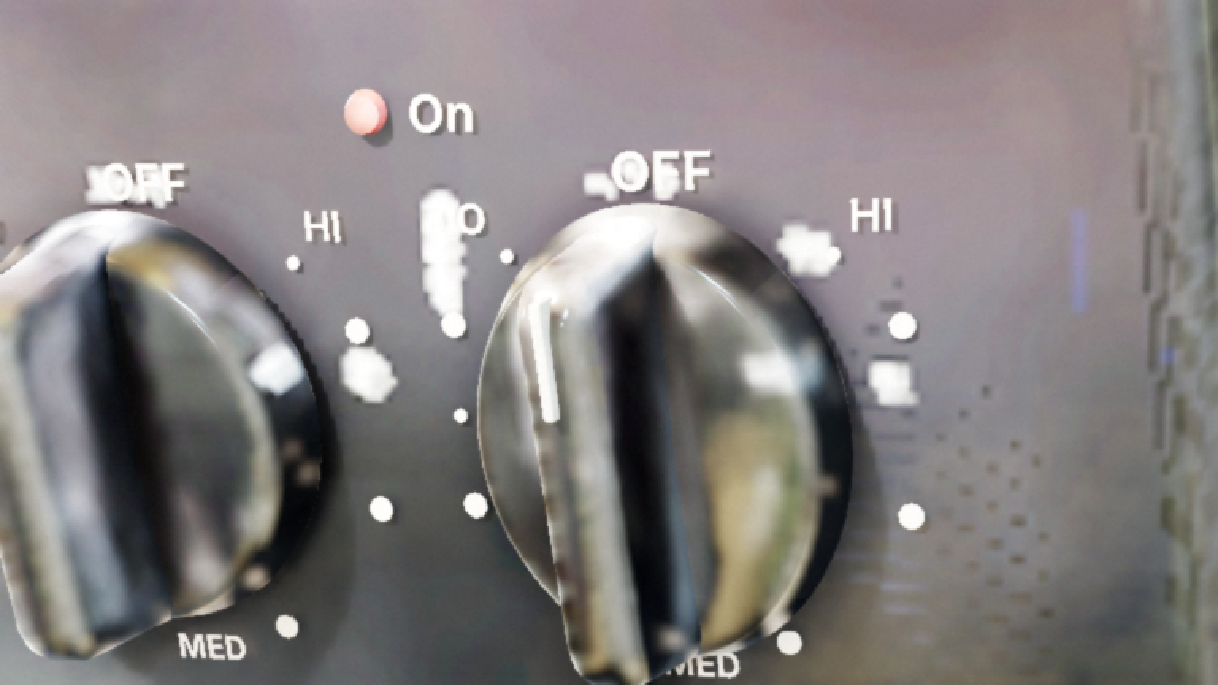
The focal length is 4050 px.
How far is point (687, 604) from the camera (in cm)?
51.1
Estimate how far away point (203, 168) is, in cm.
53.4
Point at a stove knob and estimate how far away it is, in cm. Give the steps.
Position in the image: (208, 468)
Endpoints: (160, 220), (160, 623)
Apparent size = 623 - 220 = 403 px
Real size ≈ 5.4 cm
Depth = focal length × real size / apparent size = 4050 × 5.4 / 403 = 54.3 cm
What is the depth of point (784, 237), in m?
0.504
